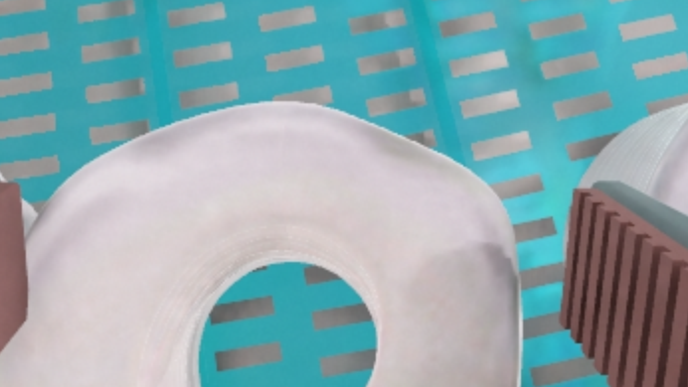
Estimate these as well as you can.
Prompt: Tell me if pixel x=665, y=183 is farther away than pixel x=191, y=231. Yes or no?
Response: Yes

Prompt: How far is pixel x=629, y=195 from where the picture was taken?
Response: Roughly 9.4 centimetres

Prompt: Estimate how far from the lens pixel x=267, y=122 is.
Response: Roughly 11.1 centimetres

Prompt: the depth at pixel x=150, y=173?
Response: Roughly 10.5 centimetres

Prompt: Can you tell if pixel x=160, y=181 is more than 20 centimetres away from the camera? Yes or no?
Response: No

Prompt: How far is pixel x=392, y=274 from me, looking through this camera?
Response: Roughly 11.2 centimetres

